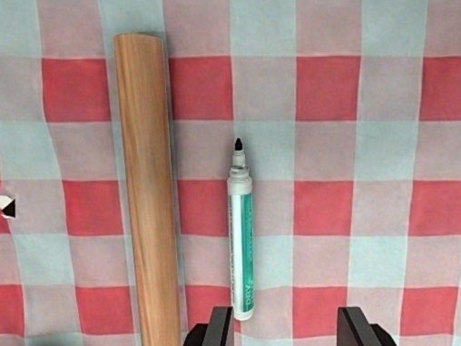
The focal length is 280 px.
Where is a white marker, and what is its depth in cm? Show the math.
Position in the image: (245, 247)
Endpoints: (238, 138), (243, 320)
Span in the image = sqrt((243 - 238)**2 + (320 - 138)**2) = 182 px
True span ~ 12.5 cm
Depth = focal length * true span / span in the image = 280 * 12.5 / 182 = 19.2 cm
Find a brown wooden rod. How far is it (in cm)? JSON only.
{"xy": [144, 141], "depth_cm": 16.0}
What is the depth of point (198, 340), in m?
0.09
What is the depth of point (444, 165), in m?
0.19
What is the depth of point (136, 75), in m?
0.15
